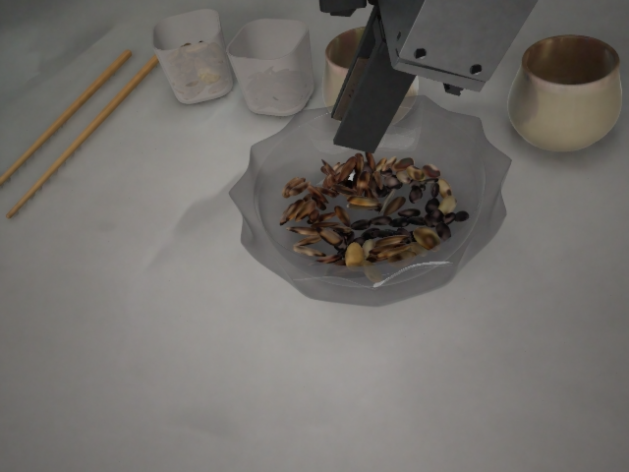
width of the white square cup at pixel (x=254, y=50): 68 mm
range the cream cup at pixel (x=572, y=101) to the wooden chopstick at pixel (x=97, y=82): 451 mm
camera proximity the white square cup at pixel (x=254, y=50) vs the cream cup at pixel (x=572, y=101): The cream cup
